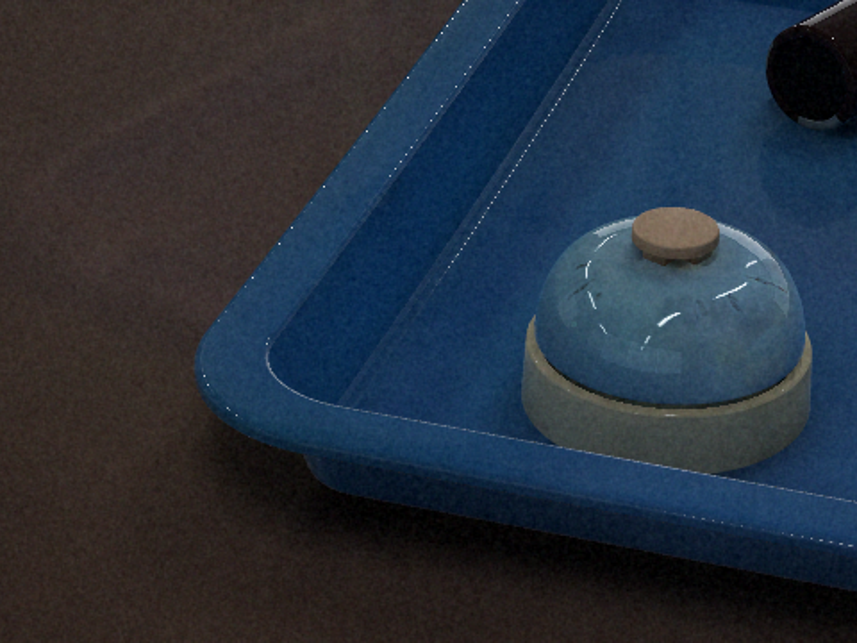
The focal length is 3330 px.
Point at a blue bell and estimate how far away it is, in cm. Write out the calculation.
Position in the image: (722, 350)
Opposite edges: (535, 311), (812, 362)
Apparent size = sqrt((812 - 535)^2 + (362 - 311)^2) = 282 px
True size: about 6.4 cm
Distance from the camera = focal length * true size / apparent size = 3330 * 6.4 / 282 = 75.6 cm
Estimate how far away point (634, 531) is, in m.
0.712
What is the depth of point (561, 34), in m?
0.916
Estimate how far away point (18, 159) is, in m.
0.872
